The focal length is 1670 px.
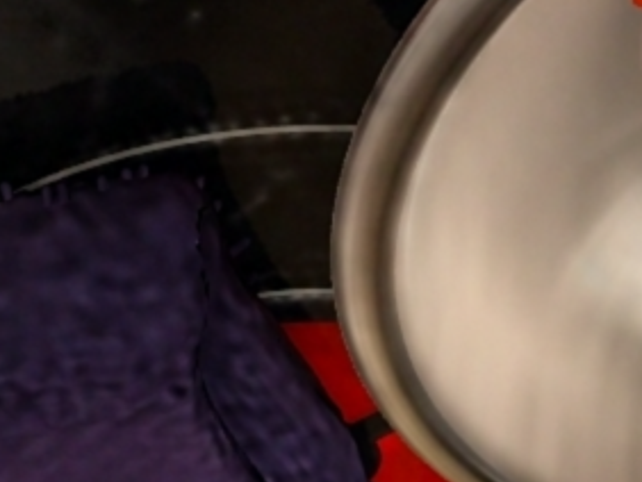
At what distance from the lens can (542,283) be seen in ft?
0.498

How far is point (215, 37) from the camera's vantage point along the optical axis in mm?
145

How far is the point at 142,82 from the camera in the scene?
0.149 meters

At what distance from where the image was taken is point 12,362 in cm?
15.3

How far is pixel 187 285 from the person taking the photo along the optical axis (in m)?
0.148

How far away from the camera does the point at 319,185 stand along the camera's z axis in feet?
0.522

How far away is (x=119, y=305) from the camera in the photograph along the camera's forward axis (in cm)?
14.8

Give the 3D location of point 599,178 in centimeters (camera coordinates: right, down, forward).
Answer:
(2.5, -0.6, 15.1)

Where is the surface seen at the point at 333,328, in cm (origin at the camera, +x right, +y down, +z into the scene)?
(0.1, 0.9, 17.5)

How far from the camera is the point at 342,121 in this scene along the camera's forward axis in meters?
0.153

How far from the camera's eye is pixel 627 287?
15.7 centimetres

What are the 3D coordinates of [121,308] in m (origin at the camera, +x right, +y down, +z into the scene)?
(-0.018, 0.006, 0.148)
